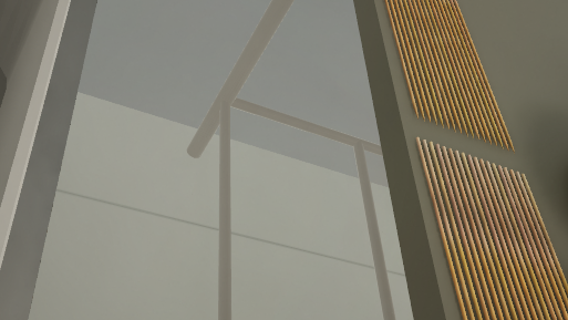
The z-distance from the camera to point (506,219) is 660mm.
The z-distance from the camera to point (434,38) is 840mm.
The z-distance from the camera to point (499,288) is 586mm.
The z-distance from the camera to point (465,63) is 836mm.
The z-distance from the camera to point (534,282) is 617mm.
The z-distance from the camera to point (523,317) is 576mm.
